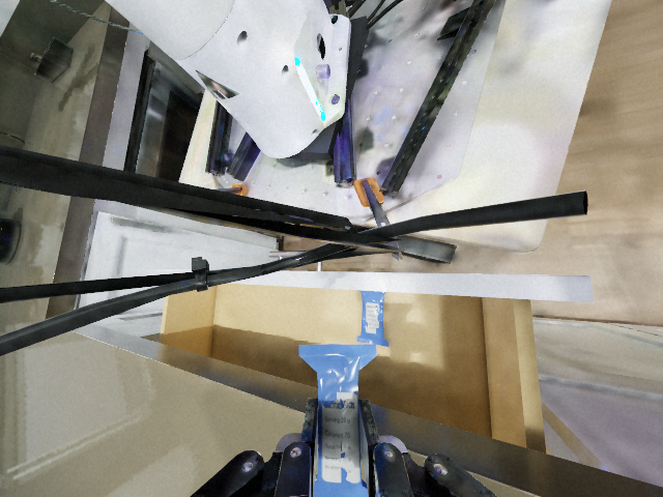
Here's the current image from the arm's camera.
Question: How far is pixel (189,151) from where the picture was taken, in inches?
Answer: 19.4

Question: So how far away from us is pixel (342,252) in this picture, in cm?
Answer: 8.3

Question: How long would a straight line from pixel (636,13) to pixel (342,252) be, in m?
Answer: 1.686

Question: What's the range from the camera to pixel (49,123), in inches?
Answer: 25.7

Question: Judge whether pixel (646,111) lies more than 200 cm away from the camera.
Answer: No.

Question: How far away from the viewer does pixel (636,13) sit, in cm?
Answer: 78.8

